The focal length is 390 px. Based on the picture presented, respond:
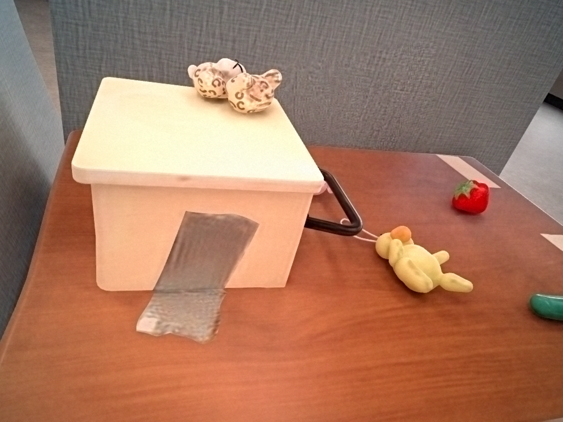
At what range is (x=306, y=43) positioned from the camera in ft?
1.541

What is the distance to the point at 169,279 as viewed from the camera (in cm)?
27.5

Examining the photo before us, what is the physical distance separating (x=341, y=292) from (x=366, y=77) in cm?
32.0

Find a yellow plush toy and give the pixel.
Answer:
(397,242)

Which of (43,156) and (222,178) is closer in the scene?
(222,178)

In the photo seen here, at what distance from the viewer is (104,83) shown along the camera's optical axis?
308 millimetres

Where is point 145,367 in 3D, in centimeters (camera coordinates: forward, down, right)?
(23.0, 9.2, -8.0)

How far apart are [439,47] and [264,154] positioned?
38.1 centimetres

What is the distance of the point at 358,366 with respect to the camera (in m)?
0.261

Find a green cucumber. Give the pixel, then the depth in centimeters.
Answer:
[552, 308], 32.9 centimeters

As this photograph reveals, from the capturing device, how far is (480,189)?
1.481 feet

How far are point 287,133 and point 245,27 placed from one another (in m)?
0.208

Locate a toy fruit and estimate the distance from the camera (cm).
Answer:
(474, 196), 45.0 cm

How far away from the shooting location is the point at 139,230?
24.6 centimetres

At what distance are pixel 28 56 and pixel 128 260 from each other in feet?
1.331

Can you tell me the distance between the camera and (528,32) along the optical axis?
54.1cm

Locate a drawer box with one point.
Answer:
(207, 181)

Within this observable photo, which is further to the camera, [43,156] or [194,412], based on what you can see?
[43,156]

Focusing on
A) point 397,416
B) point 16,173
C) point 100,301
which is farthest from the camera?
point 16,173

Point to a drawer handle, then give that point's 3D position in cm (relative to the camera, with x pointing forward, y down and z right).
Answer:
(318, 225), at (30.5, 1.1, 2.8)

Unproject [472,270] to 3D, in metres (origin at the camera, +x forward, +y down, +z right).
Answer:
(0.378, 0.057, 0.183)

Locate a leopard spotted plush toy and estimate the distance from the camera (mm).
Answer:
[238, 95], 301 mm

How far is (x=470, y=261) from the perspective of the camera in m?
0.390
